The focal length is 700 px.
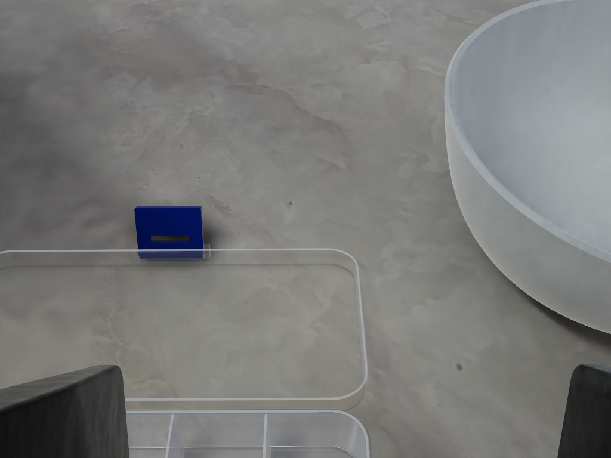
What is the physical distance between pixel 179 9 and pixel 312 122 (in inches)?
4.71

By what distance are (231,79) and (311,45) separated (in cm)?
4.7

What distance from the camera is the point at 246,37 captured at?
0.347m

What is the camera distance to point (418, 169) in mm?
278

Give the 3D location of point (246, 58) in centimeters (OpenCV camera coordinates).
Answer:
(-2.8, -8.2, 33.5)

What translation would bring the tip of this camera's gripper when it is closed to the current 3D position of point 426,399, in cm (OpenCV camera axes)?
(3.1, 2.8, 12.5)

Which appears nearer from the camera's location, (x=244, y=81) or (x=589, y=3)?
(x=589, y=3)

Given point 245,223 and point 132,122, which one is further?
point 132,122

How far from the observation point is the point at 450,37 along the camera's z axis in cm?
34.5

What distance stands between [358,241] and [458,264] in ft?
0.119

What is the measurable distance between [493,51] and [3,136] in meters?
0.202

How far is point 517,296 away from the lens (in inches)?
9.19

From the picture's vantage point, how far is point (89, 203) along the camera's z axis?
0.267m

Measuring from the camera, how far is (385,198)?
26.6 centimetres

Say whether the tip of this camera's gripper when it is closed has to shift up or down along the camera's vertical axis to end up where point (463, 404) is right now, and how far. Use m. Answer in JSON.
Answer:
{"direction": "down", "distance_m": 0.029}

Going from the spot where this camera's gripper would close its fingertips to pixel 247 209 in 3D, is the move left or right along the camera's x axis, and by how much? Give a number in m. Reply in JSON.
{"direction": "left", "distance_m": 0.027}

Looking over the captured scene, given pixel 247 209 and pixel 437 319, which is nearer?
pixel 437 319

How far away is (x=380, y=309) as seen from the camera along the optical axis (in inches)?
9.07

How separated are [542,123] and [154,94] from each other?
0.549 feet

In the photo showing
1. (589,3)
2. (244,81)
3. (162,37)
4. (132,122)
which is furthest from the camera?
(162,37)

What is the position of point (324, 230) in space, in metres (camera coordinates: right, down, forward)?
(0.007, 0.001, 0.255)

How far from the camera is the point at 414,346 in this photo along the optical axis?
220mm

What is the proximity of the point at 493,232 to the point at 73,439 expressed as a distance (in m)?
0.151

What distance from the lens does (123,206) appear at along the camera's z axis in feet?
0.870

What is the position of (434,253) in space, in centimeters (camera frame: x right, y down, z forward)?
(4.6, 0.9, 24.7)

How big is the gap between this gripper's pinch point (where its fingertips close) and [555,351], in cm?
15.5

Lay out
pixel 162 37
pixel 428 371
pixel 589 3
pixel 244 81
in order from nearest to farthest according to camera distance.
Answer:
pixel 428 371
pixel 589 3
pixel 244 81
pixel 162 37
